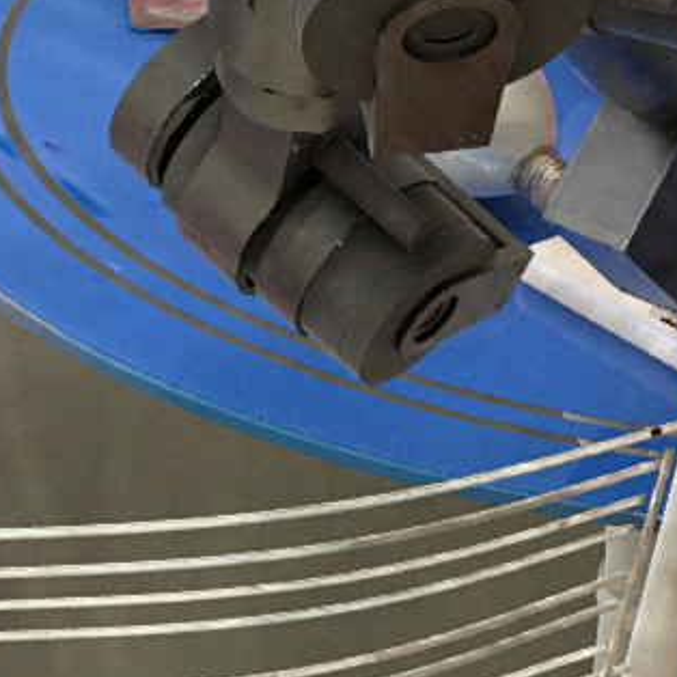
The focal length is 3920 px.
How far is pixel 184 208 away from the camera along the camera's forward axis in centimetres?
127.4

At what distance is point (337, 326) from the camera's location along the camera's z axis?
1255 millimetres

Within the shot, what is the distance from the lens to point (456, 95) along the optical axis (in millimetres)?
995

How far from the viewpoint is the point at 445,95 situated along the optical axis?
0.994 m

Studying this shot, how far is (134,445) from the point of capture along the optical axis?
2.513 metres

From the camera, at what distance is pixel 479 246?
126.3 centimetres

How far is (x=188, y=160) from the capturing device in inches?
50.02

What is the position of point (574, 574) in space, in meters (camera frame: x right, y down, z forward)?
(0.168, 0.168, 2.777)

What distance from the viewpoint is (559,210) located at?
1625mm

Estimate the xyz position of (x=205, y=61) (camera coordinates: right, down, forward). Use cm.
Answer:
(-4.3, -9.0, 127.6)

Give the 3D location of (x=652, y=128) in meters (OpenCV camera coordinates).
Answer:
(0.130, -0.087, 1.619)

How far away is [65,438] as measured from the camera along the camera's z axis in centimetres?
248.1
